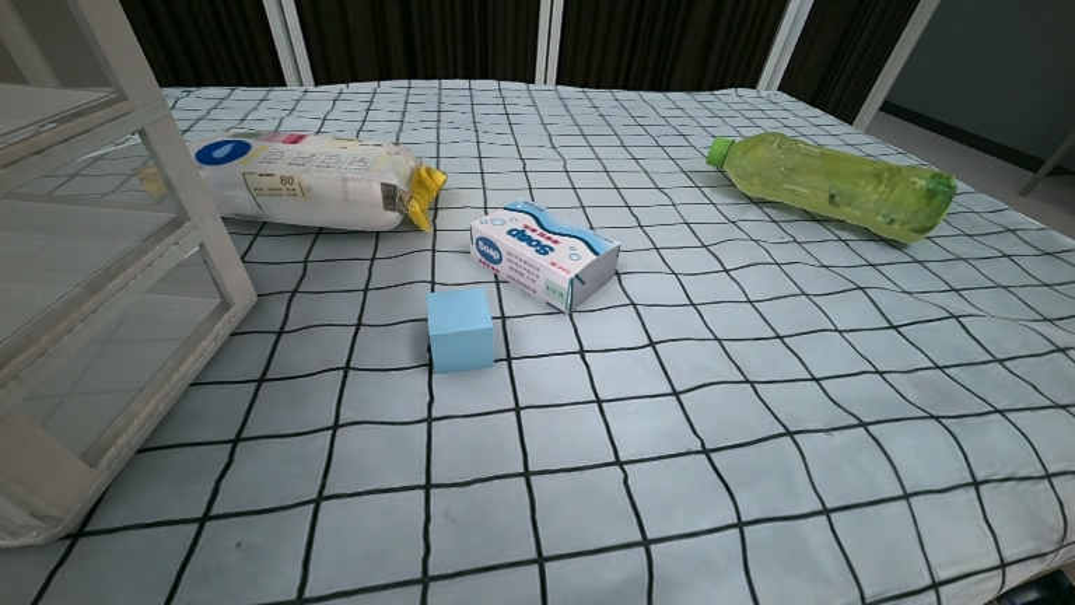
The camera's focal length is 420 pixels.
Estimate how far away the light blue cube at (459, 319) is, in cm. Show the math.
Real span ≈ 4.9 cm
Edges: (457, 290), (465, 370)
Span in pixels = √((465 − 457)² + (370 − 290)²) = 80 px
Depth = focal length × real span ÷ span in pixels = 420 × 4.9 ÷ 80 = 25.7 cm
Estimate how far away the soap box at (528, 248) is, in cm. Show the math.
Real span ≈ 11.1 cm
Edges: (472, 222), (604, 284)
Span in pixels = √((604 − 472)² + (284 − 222)²) = 146 px
Depth = focal length × real span ÷ span in pixels = 420 × 11.1 ÷ 146 = 31.9 cm
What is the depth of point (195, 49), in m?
0.79
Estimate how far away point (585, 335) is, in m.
0.29
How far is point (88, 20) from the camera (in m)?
0.17
